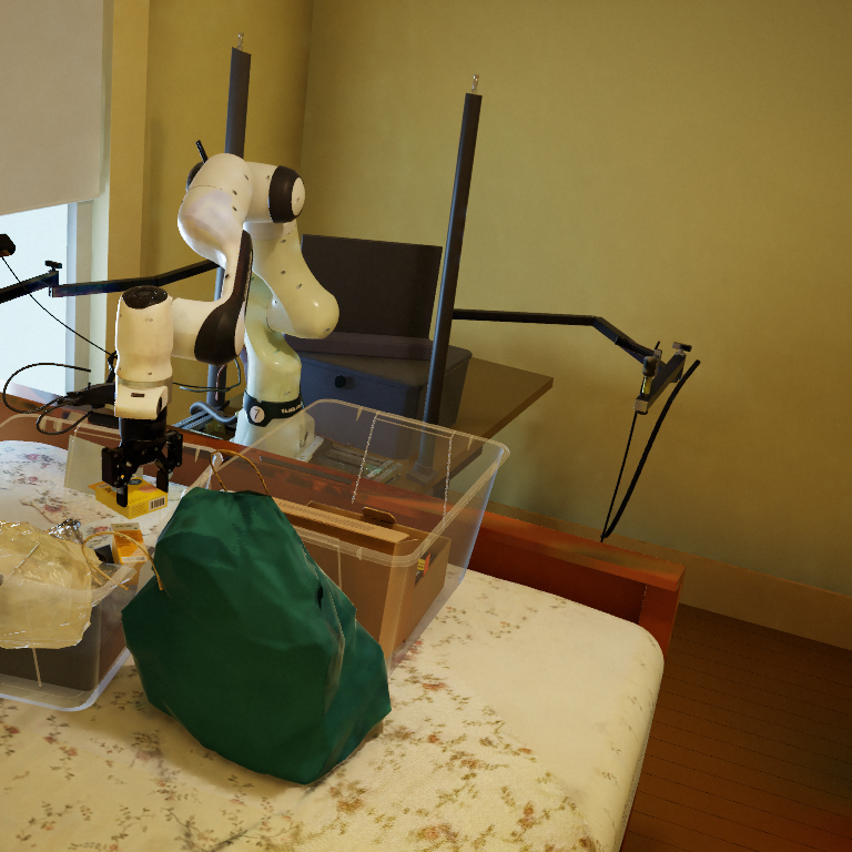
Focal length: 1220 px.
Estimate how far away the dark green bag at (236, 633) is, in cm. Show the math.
Actual size ≈ 40.2 cm
Endpoints: (163, 529), (332, 768)
Size in pixels = √((332 - 163)² + (768 - 529)²) = 293 px
Depth = focal length × actual size / size in pixels = 1220 × 40.2 / 293 = 167.4 cm
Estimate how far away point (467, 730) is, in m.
1.823
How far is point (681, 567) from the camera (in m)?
2.240
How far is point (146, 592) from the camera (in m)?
1.740
